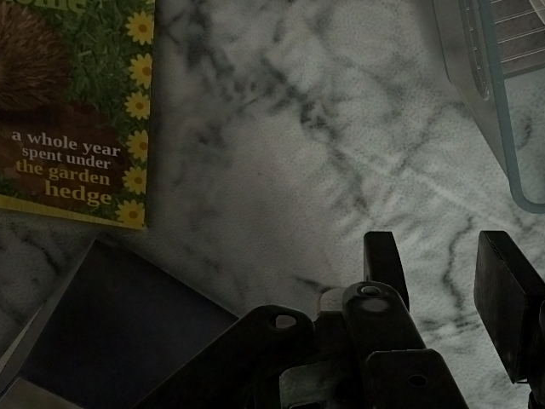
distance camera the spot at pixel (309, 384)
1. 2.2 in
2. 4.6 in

2

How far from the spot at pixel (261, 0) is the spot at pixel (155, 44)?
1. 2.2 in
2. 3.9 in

1

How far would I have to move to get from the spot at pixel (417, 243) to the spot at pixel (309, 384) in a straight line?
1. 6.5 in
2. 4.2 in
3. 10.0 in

3

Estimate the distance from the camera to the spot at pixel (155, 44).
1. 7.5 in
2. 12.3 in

2

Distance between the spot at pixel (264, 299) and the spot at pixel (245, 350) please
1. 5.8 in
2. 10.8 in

2

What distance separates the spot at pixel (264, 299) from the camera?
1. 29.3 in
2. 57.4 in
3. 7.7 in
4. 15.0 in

4

